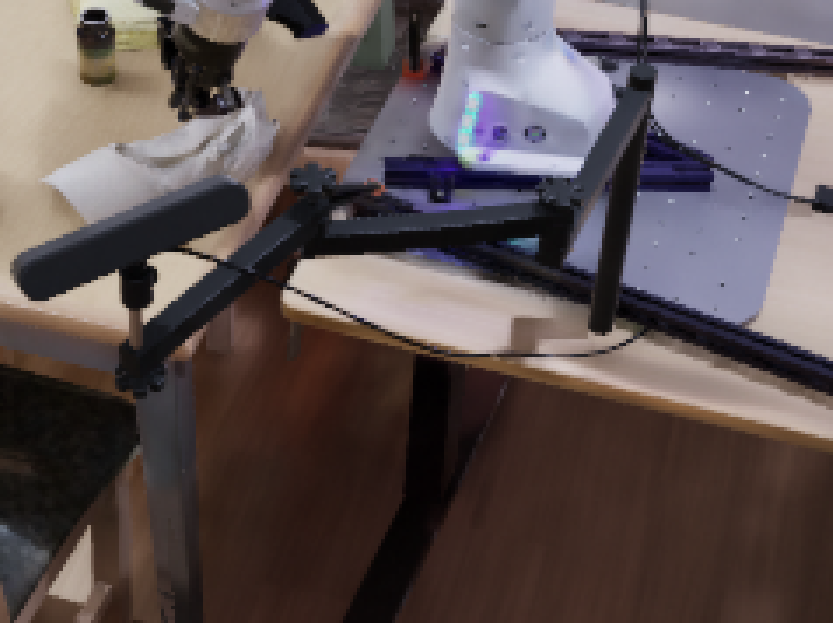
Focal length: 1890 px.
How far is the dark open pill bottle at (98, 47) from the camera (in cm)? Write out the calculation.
True size ~ 9.3 cm
Opposite edges: (98, 7), (98, 86)
Size in pixels = 86 - 7 = 79 px
Distance = focal length * true size / size in pixels = 1890 * 9.3 / 79 = 222.5 cm
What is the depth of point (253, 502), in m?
2.802
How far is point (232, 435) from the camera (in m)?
2.908
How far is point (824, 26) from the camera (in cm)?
295.6
